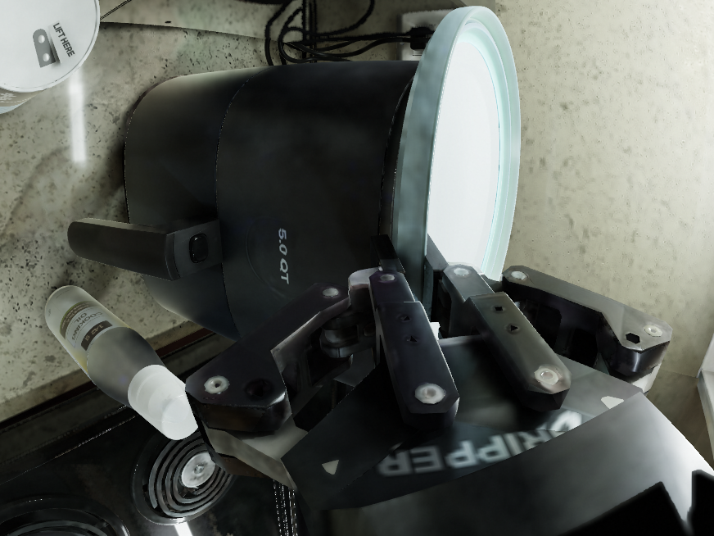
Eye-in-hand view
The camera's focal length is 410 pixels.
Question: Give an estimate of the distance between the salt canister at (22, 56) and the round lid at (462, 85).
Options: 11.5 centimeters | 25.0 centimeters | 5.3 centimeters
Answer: 25.0 centimeters

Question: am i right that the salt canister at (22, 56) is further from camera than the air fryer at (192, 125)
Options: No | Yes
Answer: No

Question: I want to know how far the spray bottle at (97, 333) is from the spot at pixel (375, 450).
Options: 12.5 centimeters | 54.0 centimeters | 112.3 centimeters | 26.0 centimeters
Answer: 26.0 centimeters

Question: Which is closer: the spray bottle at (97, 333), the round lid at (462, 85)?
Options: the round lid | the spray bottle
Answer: the round lid

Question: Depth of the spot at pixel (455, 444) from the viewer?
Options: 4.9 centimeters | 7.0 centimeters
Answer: 7.0 centimeters

